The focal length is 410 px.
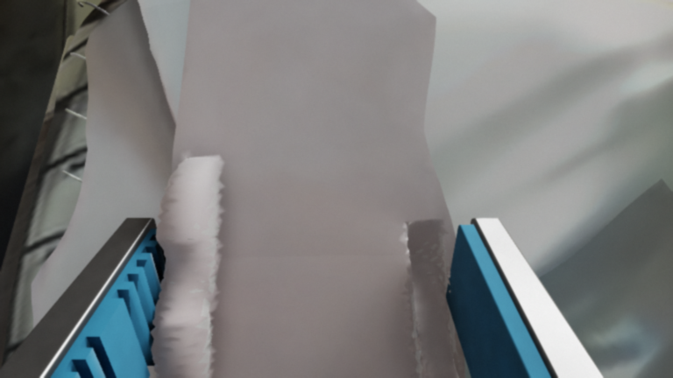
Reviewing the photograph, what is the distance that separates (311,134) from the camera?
0.315 ft

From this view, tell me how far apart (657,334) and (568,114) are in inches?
3.17

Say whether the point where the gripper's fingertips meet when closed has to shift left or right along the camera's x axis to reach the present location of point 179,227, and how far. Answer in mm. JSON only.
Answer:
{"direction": "left", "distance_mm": 25}

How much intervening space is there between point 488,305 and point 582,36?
5.67 inches

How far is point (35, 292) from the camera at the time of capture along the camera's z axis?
0.121 m

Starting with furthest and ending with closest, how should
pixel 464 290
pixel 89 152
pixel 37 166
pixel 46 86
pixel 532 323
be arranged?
pixel 46 86 → pixel 37 166 → pixel 89 152 → pixel 464 290 → pixel 532 323

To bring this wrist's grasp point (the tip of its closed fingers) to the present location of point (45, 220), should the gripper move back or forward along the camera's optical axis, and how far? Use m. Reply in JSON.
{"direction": "forward", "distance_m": 0.039}

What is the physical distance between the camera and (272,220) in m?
0.094

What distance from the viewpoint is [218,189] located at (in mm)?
94

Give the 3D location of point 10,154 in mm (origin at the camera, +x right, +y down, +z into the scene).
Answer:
(-137, -15, 173)

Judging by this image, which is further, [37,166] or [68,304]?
[37,166]

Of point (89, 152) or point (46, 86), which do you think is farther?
point (46, 86)

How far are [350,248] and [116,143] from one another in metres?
0.089

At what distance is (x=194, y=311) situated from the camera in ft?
0.269

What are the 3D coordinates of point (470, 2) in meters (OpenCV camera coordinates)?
(0.054, -0.075, 0.165)

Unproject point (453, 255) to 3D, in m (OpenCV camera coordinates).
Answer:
(0.026, 0.015, 0.091)

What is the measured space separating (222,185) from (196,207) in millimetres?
13

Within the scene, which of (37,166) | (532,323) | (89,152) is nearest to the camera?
(532,323)

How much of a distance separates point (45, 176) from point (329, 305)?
0.355ft

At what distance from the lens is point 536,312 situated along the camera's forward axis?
0.211ft

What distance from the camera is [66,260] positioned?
0.124 metres

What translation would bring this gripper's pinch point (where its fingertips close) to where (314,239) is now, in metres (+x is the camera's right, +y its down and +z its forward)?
(0.000, -0.005, 0.001)

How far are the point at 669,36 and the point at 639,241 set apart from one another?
3.54 inches

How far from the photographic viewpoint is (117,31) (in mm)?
142

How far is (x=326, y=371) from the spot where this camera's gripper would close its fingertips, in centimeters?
2.4

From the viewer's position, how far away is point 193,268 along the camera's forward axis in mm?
82

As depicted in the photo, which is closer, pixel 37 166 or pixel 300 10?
pixel 300 10
